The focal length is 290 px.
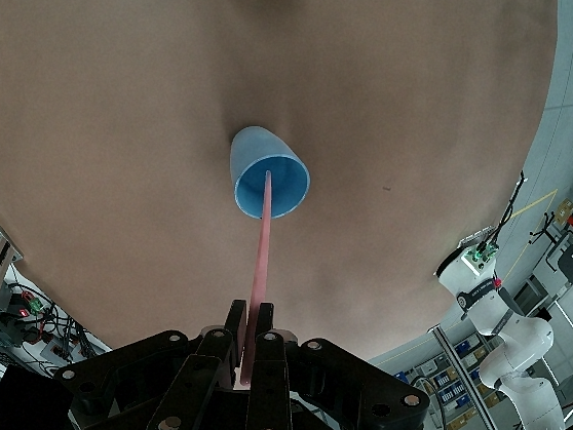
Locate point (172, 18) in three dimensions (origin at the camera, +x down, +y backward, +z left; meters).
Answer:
(-0.207, -0.234, 0.117)

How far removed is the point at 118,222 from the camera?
1.211ft

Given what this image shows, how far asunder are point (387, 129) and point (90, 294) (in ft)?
1.957

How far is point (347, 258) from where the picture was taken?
0.588 metres

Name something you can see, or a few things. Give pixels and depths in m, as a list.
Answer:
- pink chopstick (264, 246): 0.193 m

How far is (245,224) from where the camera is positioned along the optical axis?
1.463ft

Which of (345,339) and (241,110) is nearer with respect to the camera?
(241,110)

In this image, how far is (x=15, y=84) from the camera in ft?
0.658

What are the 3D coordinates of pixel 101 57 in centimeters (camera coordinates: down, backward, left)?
(-17.3, -23.2, 19.8)

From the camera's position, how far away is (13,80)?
0.644 feet

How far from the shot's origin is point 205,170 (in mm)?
366

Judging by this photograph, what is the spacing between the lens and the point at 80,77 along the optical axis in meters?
0.235

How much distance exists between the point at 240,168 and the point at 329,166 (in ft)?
0.627

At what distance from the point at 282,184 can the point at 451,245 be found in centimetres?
62.3

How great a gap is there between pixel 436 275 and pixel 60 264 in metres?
0.972

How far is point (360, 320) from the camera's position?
2.747ft

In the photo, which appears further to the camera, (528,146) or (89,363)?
(528,146)

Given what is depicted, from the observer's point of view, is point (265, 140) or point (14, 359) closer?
point (265, 140)
